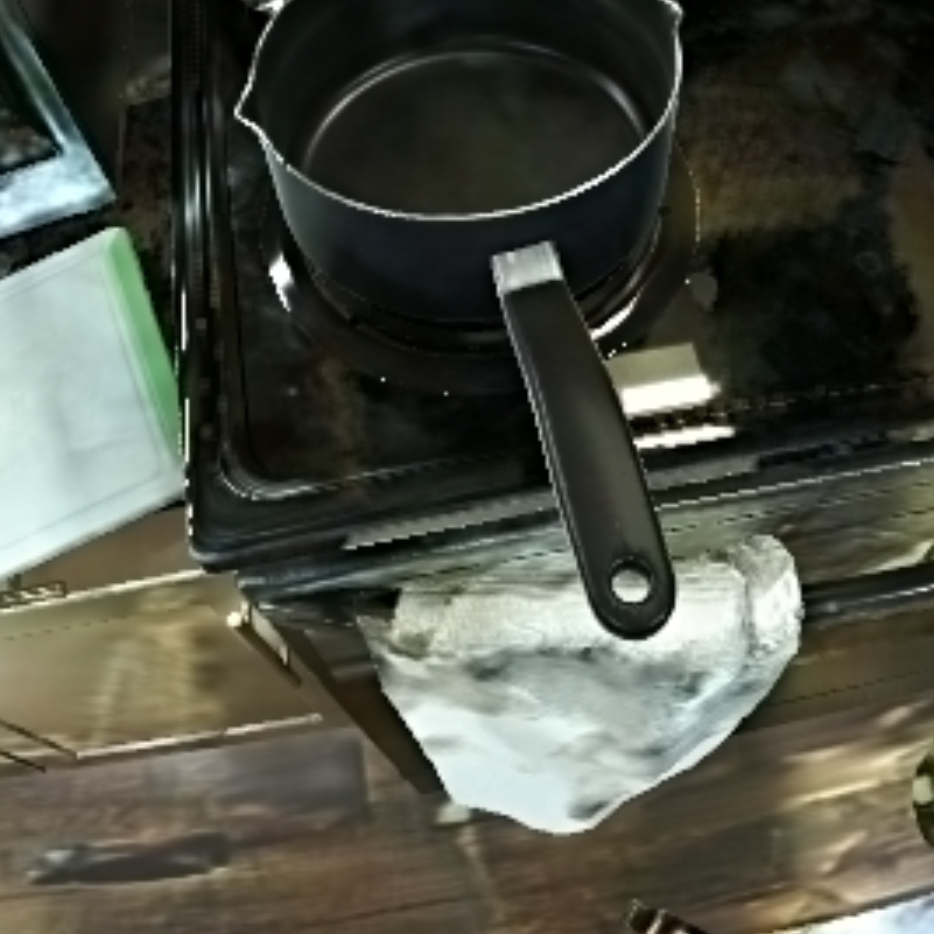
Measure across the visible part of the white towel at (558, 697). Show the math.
Physical size: about 22.3 cm
Edges: (402, 719), (783, 668)
Apparent size = sqrt((783 - 402)^2 + (719 - 668)^2) = 384 px
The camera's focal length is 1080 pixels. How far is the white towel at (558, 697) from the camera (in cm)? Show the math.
Depth = focal length * physical size / apparent size = 1080 * 22.3 / 384 = 62.7 cm
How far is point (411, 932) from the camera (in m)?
1.31
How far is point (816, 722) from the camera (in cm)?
133.6
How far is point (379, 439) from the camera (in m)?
0.52
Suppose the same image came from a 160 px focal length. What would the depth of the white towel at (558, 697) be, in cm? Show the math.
Depth = focal length * physical size / apparent size = 160 * 22.3 / 384 = 9.3 cm
